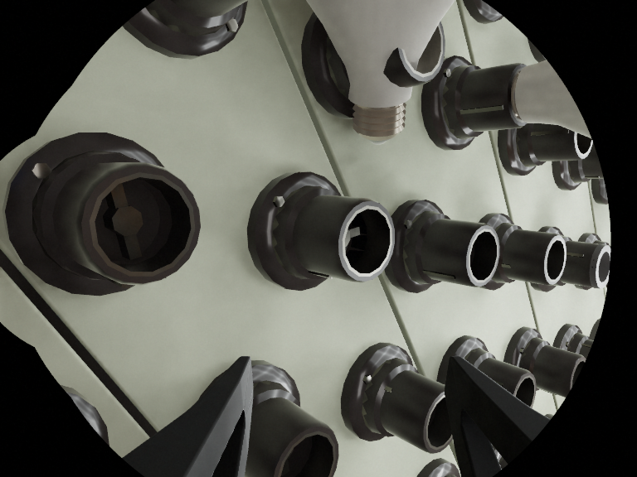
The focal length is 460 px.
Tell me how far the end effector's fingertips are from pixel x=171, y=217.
7.9cm.
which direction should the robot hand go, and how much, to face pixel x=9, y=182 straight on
Left by 11.1cm, up by 4.2cm.
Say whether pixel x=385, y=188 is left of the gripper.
No.
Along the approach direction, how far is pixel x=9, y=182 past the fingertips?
4.4cm.
